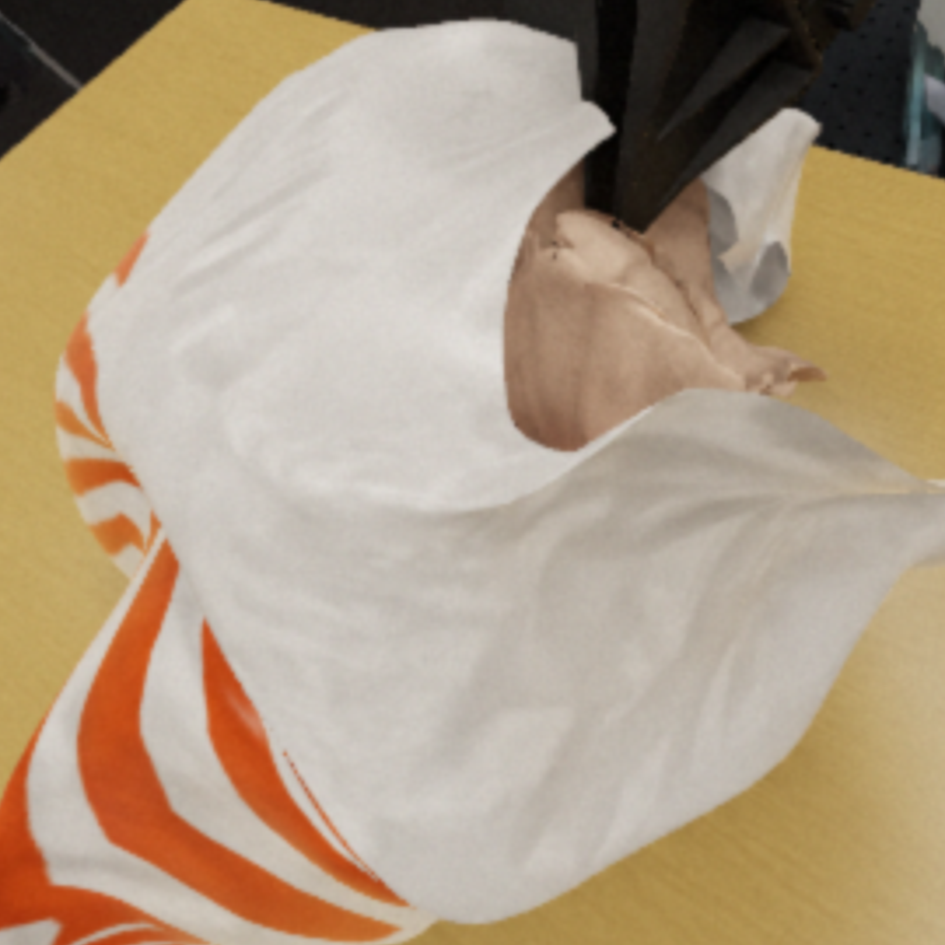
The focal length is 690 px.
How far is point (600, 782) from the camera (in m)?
0.160
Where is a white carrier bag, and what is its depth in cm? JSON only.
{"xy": [299, 659], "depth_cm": 13.0}
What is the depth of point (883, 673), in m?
0.313
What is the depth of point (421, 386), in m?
0.146
